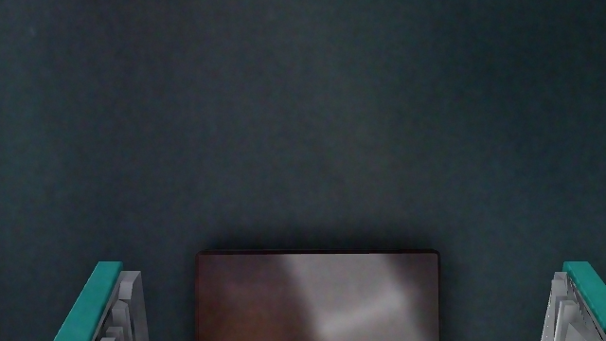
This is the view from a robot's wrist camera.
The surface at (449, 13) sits 16.2 cm from the camera.
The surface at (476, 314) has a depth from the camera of 15.9 cm.
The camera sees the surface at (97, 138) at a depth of 16.1 cm.
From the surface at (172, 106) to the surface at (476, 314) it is 8.4 cm.
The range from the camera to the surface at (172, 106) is 16.1 cm.
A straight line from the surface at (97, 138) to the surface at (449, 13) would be 8.6 cm long.
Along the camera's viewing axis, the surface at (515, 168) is 16.0 cm out.
